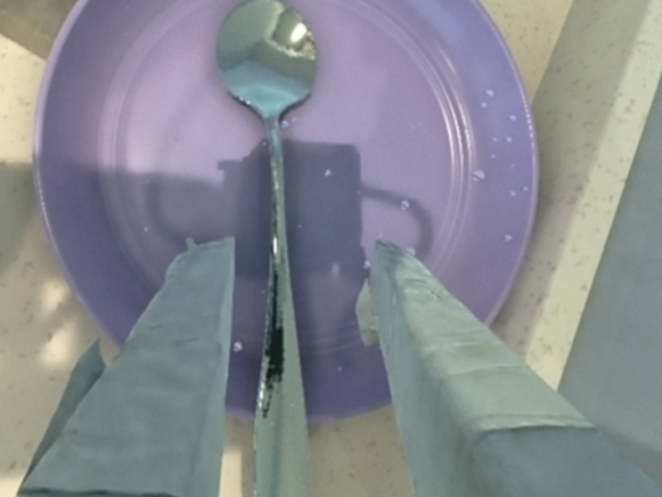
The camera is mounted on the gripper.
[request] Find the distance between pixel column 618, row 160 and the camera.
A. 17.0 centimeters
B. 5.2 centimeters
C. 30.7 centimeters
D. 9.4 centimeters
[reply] A.
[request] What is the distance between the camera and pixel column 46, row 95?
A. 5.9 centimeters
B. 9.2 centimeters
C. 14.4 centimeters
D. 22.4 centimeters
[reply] B.
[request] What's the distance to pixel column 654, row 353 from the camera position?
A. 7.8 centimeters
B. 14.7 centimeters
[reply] B.
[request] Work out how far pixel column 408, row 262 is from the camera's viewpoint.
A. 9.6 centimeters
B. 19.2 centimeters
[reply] A.
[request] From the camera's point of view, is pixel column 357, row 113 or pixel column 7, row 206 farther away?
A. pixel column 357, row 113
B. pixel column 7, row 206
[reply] A.
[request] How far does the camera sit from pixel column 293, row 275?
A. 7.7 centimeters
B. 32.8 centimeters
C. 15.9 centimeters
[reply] C.
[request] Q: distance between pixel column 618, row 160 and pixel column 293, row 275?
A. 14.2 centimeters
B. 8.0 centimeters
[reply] A.
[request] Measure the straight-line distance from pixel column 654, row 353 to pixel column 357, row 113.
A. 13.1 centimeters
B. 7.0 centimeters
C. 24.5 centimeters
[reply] A.
